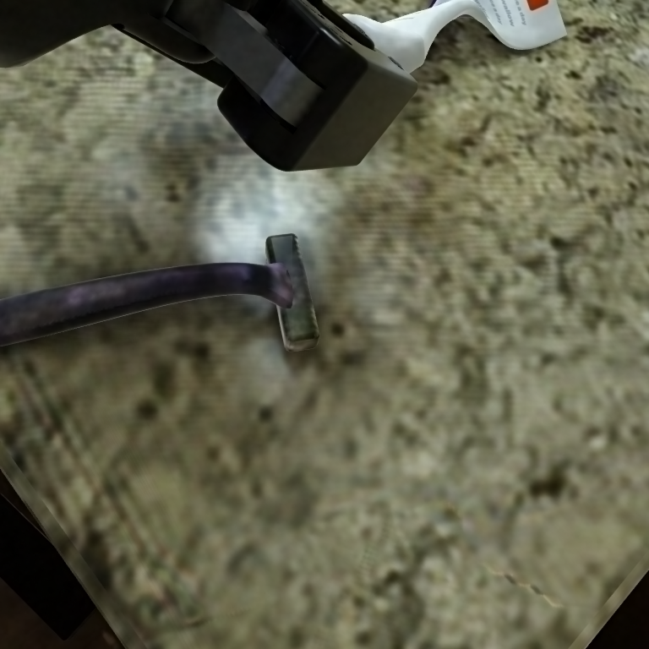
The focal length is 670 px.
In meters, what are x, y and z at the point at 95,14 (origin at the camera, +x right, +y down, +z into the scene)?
(-0.041, -0.055, 0.119)

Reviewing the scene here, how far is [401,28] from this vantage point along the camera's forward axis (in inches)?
9.66

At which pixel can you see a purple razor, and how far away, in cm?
(142, 289), 19.3 cm

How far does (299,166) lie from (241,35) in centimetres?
2.7

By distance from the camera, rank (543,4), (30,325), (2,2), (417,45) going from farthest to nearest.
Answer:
(543,4) > (417,45) > (30,325) > (2,2)

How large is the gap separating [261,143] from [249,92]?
11mm

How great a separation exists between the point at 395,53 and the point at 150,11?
0.133 m

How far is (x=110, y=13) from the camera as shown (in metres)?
0.120

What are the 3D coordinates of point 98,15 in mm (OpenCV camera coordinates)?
(-40, -55, 119)

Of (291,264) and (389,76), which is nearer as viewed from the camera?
(389,76)

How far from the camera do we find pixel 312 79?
12.7 cm

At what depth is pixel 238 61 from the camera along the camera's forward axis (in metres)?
0.131

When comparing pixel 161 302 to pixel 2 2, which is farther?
pixel 161 302

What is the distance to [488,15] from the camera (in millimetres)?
278

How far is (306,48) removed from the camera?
125 mm

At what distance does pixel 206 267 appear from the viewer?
198 millimetres

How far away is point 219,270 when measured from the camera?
7.79 inches
